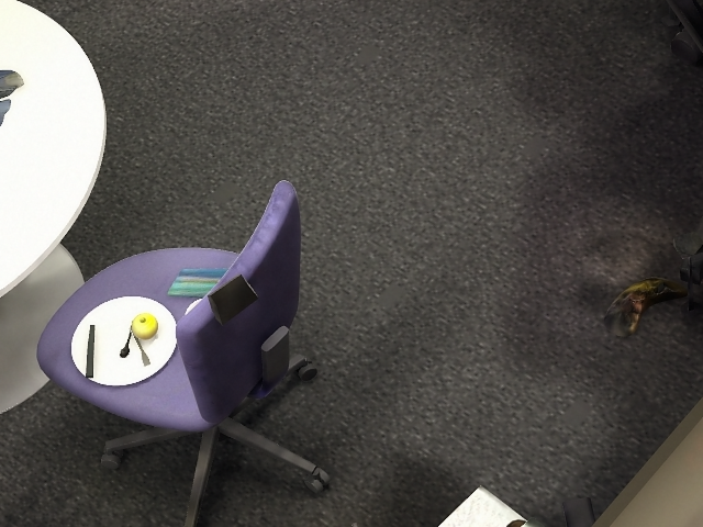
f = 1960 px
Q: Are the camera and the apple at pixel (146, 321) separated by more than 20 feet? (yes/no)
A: no
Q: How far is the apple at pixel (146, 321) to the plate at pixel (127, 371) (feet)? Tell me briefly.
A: ~0.4 feet
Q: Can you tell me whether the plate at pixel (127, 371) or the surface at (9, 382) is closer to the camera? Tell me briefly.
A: The plate at pixel (127, 371), it seems.
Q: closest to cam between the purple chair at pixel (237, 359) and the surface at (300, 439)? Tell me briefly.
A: The purple chair at pixel (237, 359), I think.
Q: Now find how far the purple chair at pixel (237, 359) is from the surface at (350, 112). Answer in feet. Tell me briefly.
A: Best guess: 5.1 feet.
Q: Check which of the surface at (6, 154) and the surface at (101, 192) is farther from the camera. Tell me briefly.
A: Looks like the surface at (101, 192).
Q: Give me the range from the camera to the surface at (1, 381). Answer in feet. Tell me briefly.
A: Roughly 17.7 feet from the viewpoint.
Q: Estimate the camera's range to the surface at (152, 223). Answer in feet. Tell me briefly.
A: Maybe 18.6 feet.
